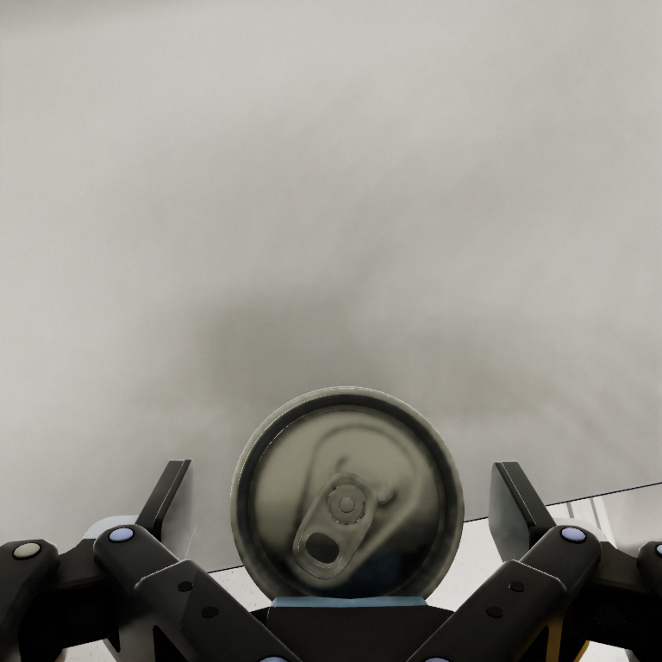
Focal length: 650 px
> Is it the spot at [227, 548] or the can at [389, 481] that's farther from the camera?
The spot at [227, 548] is more distant.
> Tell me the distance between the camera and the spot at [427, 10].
The camera is 295 millimeters from the spot at [427, 10].
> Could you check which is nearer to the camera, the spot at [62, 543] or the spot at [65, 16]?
The spot at [62, 543], I think.
